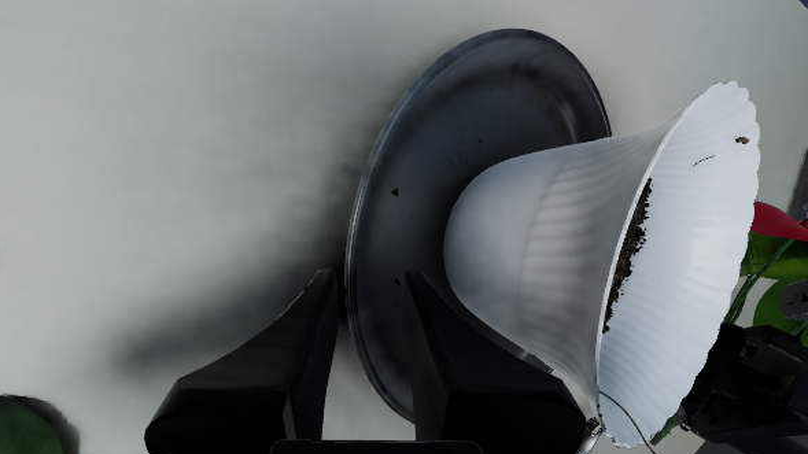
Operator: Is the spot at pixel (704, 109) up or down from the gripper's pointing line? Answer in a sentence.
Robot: Move up.
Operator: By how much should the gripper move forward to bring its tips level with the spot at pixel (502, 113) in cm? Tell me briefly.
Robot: Something like 8.2 cm.
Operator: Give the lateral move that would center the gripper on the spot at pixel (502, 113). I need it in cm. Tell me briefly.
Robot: Should be 6.7 cm right.
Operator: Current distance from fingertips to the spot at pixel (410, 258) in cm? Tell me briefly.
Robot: 4.0 cm from the fingertips.
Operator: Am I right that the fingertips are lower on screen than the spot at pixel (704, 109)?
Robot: Yes.
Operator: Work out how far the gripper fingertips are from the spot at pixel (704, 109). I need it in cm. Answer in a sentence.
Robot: That's about 12.6 cm.
